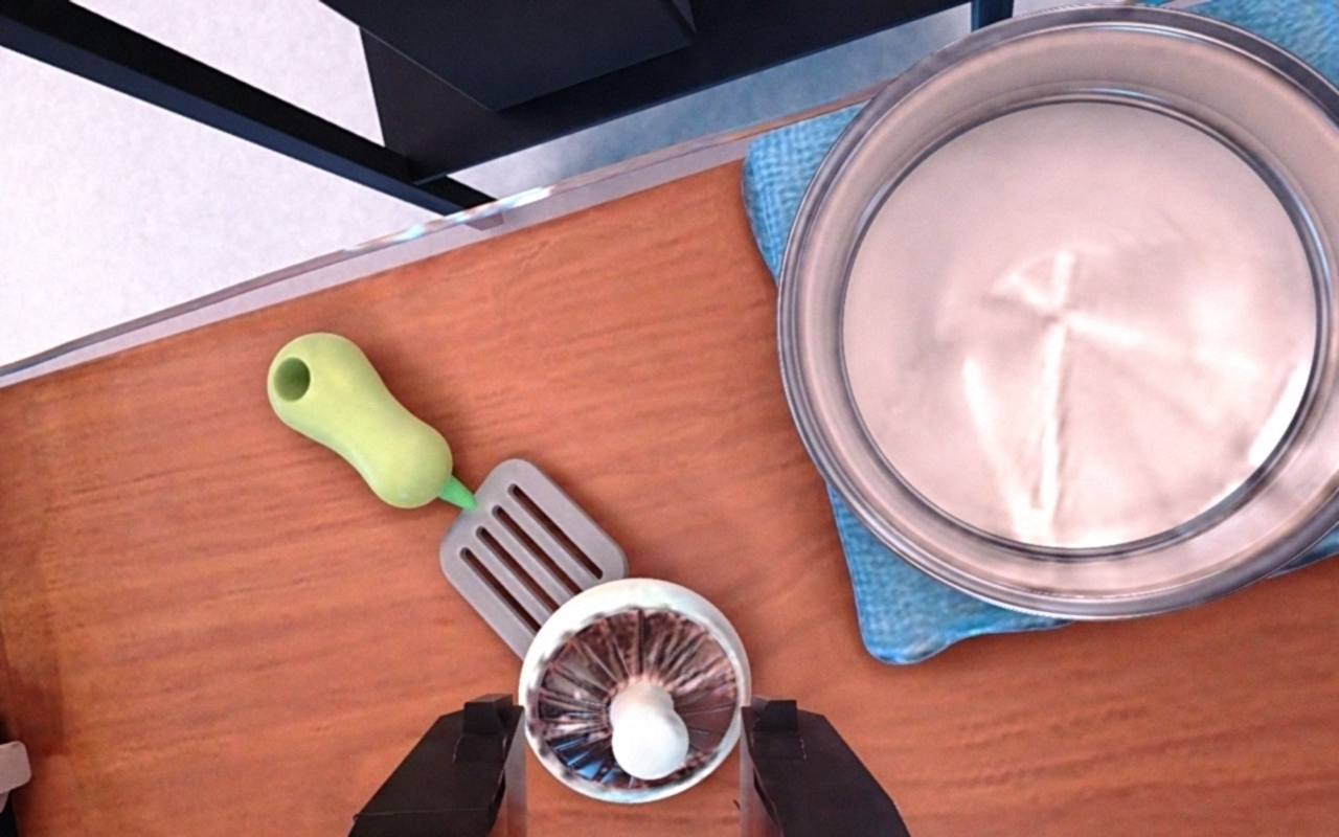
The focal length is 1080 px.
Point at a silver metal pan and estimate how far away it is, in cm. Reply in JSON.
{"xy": [1096, 359], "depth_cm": 19.6}
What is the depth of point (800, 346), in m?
0.184
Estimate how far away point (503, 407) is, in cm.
23.9
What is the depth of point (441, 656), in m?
0.244
